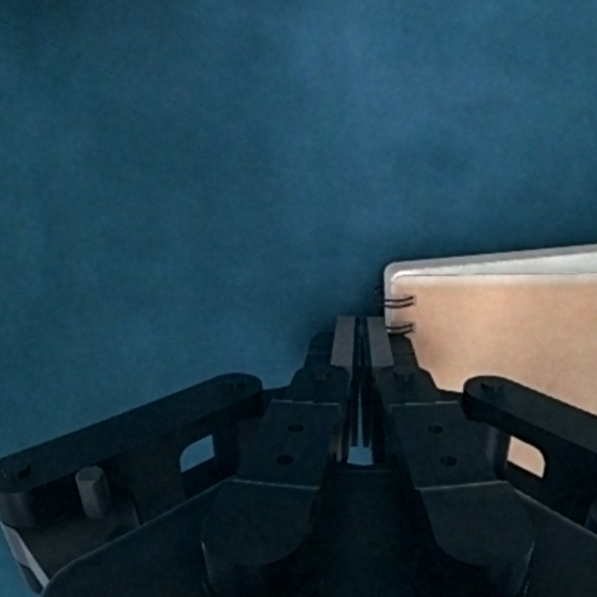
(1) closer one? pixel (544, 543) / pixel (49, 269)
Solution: Pixel (544, 543)
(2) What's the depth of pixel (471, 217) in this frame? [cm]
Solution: Approximately 14.9cm
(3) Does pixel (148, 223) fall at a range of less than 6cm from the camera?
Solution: No
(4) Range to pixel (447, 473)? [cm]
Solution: Approximately 7.0cm
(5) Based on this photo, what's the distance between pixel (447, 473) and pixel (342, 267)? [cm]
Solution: Approximately 8.9cm
